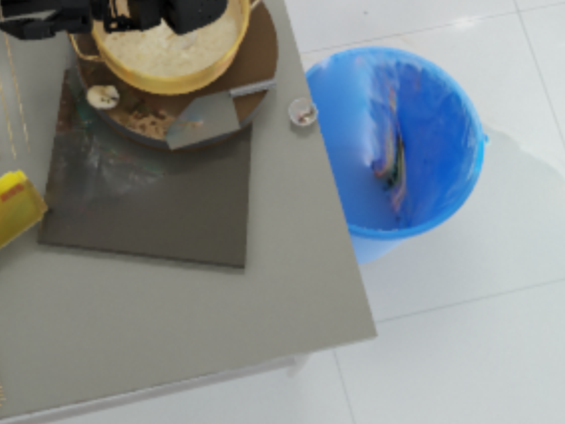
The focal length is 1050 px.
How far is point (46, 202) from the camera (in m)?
2.02
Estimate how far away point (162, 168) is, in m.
2.06
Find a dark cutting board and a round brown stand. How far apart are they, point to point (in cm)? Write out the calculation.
Dark cutting board: at (134, 180), depth: about 204.9 cm
Round brown stand: at (144, 108), depth: about 202.4 cm
Gap in the image plane: about 13.8 cm
Depth gap = 204.9 - 202.4 = 2.5 cm
Distance = sqrt(gap in the image plane^2 + depth gap^2) = sqrt(13.8^2 + 2.5^2) = 14.0 cm
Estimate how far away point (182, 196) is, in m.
2.05
